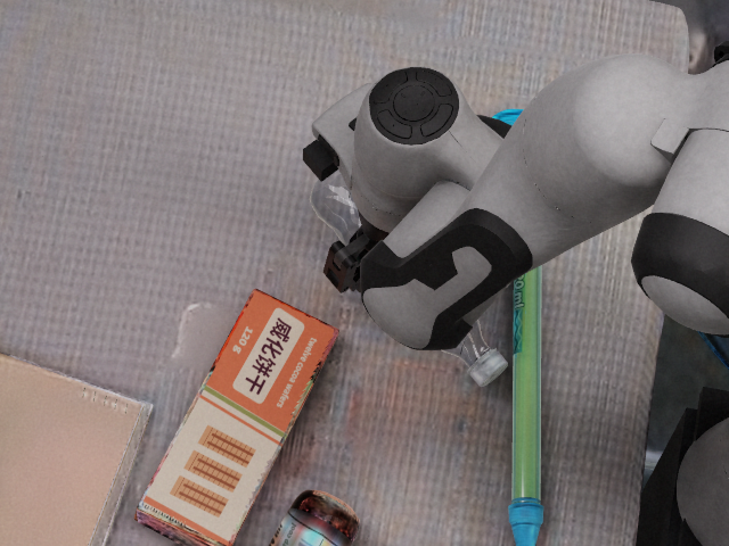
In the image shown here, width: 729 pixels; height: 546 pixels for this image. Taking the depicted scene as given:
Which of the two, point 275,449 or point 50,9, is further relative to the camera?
point 50,9

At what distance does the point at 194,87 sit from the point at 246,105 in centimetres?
5.1

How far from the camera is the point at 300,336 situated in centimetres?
236.5

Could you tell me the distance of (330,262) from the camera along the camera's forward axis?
2296mm

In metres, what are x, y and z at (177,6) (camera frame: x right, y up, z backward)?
(-0.173, 0.247, -2.503)

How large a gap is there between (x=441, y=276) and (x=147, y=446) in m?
0.472

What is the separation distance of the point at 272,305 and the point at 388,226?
0.675 ft

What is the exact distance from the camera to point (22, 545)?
231.2 cm

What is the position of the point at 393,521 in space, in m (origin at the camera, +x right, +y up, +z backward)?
(0.025, -0.216, -2.348)

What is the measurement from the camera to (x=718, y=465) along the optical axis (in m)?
2.237

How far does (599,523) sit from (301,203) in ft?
1.296

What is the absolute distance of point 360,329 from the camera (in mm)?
2405

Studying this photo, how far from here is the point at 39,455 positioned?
2.338 meters

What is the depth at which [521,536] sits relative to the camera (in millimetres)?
2323

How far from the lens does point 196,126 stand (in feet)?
8.082

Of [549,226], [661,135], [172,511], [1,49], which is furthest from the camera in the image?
[1,49]

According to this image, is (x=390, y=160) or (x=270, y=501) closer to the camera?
(x=390, y=160)
